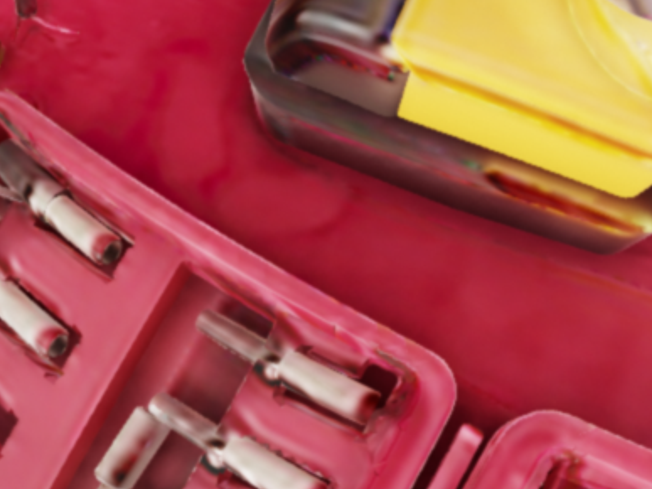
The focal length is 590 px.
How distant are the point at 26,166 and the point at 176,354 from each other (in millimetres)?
51

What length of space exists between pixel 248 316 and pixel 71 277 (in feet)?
0.12

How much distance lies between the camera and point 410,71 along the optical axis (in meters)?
0.09

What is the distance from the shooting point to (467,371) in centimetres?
12.0

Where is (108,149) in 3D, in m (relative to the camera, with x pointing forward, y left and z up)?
(0.133, 0.052, 0.021)

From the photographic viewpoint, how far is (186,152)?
0.434ft

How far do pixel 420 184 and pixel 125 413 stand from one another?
7.8cm

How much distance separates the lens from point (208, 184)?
0.13 m

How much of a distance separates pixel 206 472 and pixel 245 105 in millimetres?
82

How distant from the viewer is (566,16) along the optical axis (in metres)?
0.09

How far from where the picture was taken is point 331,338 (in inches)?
4.26

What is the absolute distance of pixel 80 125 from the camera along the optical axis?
134mm

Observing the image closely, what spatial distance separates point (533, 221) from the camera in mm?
120

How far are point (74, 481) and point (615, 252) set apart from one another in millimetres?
127

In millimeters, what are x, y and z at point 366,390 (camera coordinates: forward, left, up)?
(105, -7, -27)

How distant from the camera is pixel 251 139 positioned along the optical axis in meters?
0.13

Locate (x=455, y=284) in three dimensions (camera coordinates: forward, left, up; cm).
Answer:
(12.5, -2.8, -0.9)
